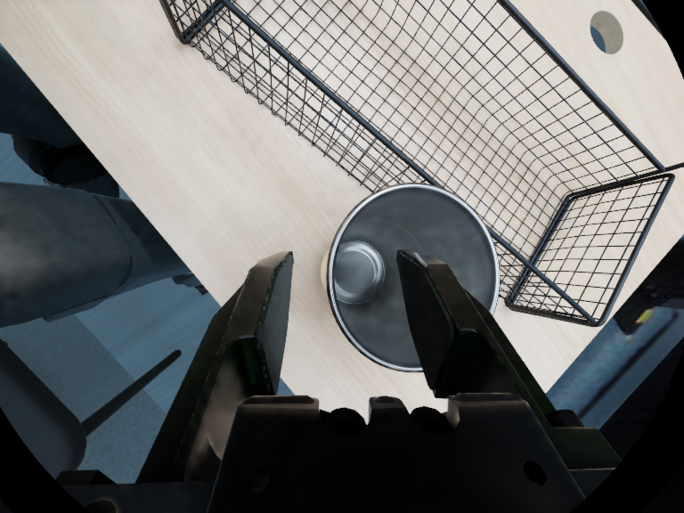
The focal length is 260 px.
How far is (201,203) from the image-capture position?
203 millimetres

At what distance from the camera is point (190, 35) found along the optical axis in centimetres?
20.3

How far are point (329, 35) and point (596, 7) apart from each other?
32.6cm

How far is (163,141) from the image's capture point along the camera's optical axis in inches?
7.83

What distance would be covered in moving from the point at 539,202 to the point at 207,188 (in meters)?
0.32

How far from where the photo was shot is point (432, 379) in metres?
0.07

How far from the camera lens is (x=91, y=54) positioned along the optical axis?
0.626 feet

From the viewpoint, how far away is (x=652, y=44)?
0.32 meters

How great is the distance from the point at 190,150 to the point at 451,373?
0.23 meters

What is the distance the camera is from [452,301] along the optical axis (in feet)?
0.22

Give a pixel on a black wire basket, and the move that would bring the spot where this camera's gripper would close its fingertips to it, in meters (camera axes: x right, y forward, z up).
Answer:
(615, 120), offset (0.208, 0.091, 0.105)

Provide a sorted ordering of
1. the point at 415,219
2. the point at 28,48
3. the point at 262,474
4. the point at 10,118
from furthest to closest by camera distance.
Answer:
the point at 10,118
the point at 28,48
the point at 415,219
the point at 262,474

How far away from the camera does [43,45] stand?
18.5cm

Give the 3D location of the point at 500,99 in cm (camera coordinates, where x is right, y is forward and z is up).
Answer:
(16.1, 26.9, 16.0)

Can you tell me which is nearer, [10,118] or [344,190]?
[344,190]

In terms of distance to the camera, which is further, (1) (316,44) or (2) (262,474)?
(1) (316,44)

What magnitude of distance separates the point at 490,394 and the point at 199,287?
30.93 inches

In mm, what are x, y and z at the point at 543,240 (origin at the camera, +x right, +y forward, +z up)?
(206, 269, 16)
